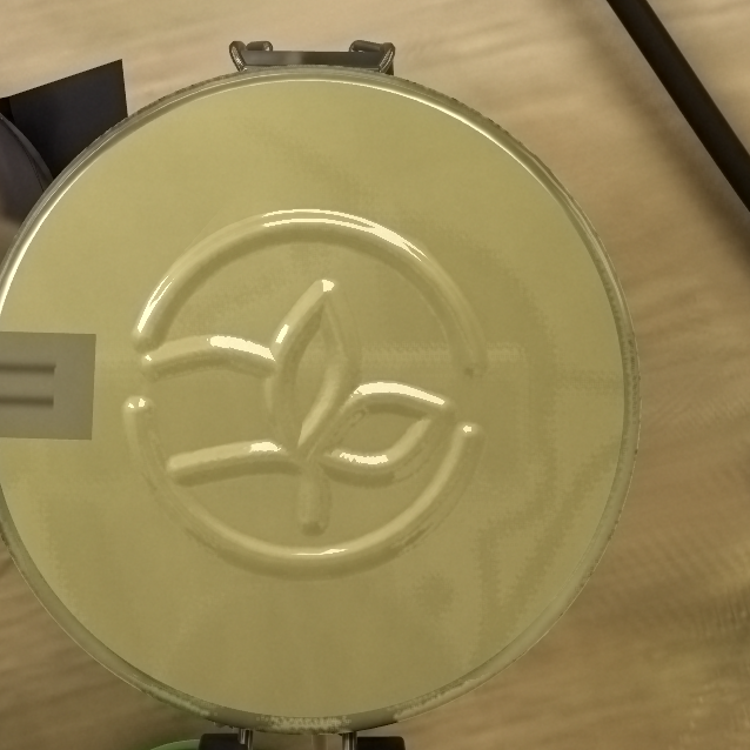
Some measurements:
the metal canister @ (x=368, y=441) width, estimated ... 9.0 centimeters
